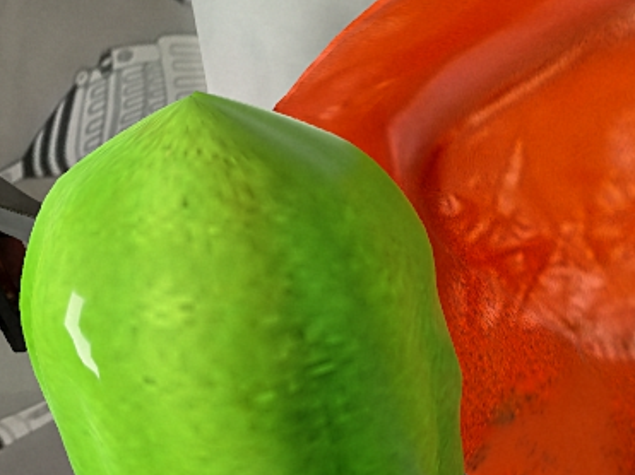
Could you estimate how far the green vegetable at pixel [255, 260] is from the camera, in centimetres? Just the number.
4
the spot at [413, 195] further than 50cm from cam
no
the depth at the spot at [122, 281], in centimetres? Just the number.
4
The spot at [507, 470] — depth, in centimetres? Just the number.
19
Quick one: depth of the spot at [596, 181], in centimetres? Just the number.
19
